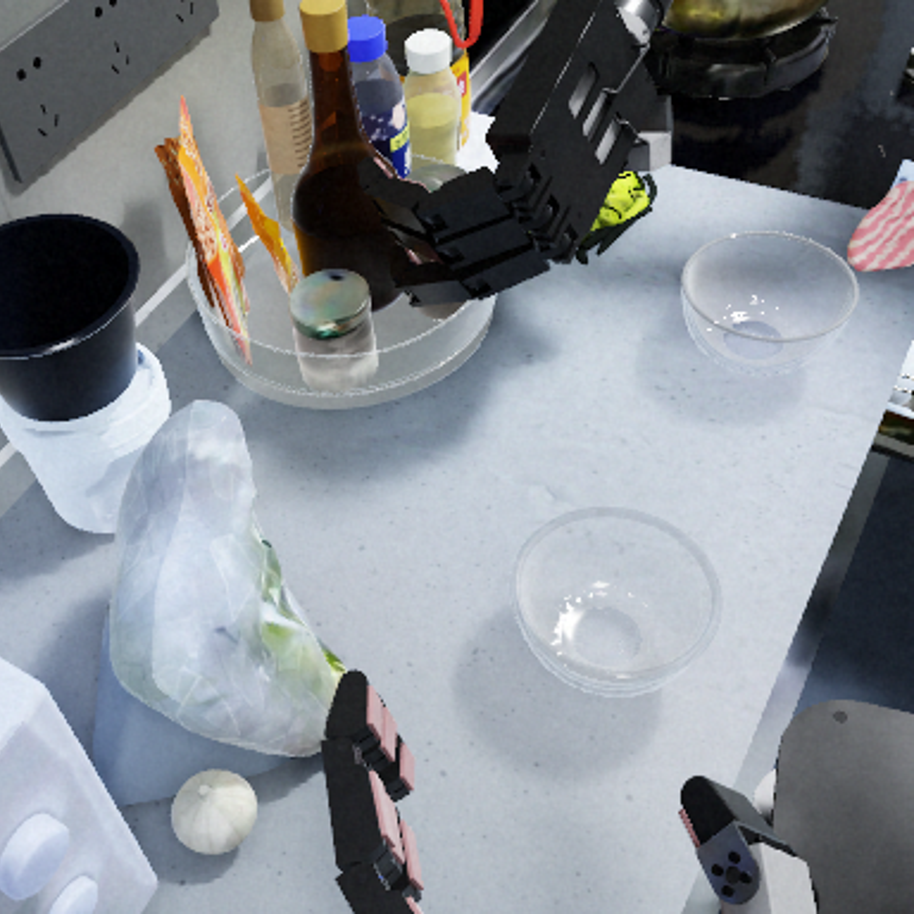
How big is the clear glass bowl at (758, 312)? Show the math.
Real size ≈ 12.7 cm
Opposite edges: (683, 303), (856, 303)
Apparent size = 856 - 683 = 173 px
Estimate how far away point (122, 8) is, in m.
0.799
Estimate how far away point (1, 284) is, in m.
0.783
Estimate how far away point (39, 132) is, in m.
0.770
